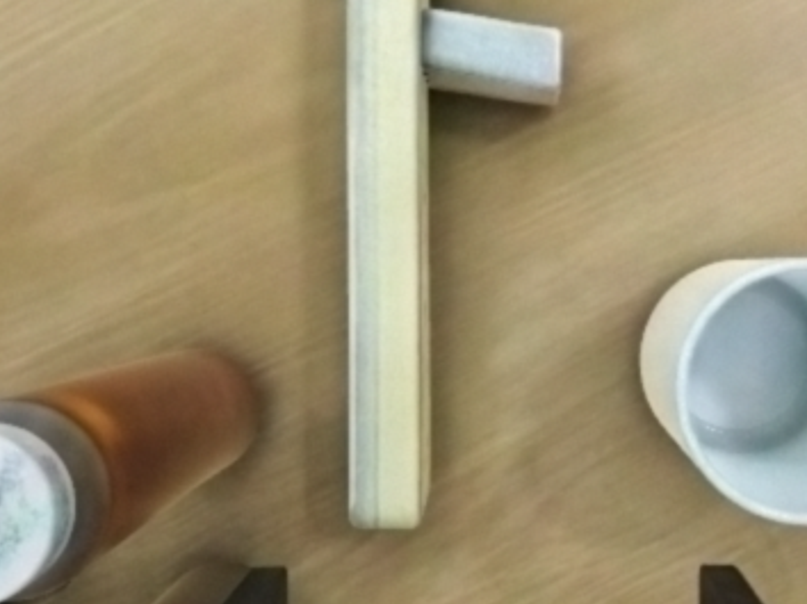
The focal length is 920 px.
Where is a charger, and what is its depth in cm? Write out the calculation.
Pixel: (520, 49)
Endpoints: (421, 46), (562, 68)
Apparent size = √((562 − 421)² + (68 − 46)²) = 143 px
Real size ≈ 4.9 cm
Distance = focal length × real size ÷ apparent size = 920 × 4.9 ÷ 143 = 31.5 cm
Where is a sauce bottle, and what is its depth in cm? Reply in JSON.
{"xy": [103, 438], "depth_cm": 22.5}
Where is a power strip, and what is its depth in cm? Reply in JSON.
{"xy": [381, 322], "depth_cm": 30.6}
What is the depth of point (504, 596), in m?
0.355
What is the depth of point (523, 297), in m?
0.357
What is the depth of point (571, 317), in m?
0.357
